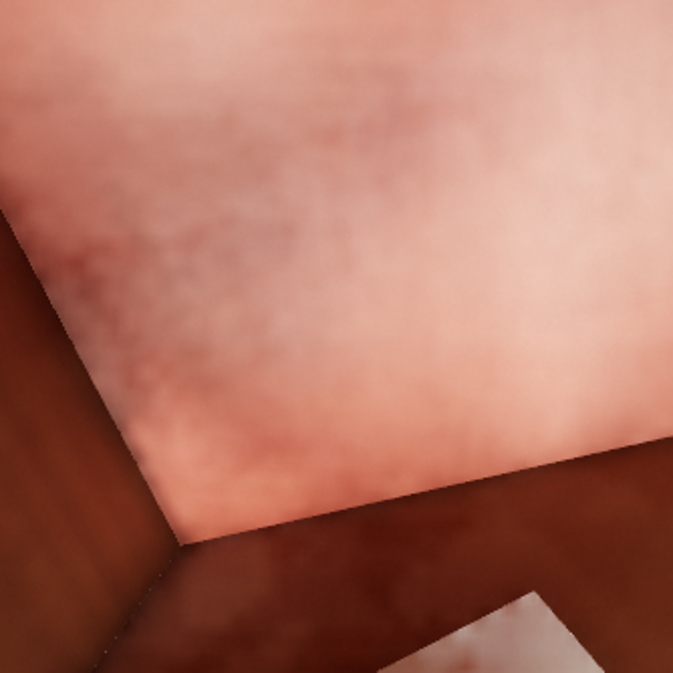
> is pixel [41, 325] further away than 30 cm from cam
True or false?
false
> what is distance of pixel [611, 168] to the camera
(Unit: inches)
7.8 in
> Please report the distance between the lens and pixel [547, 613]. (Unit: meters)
0.164 m
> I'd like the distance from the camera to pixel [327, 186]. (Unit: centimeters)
22.1 cm
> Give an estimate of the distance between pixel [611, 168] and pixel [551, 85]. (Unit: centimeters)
3.3 cm
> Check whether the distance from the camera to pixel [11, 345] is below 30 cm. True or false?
true
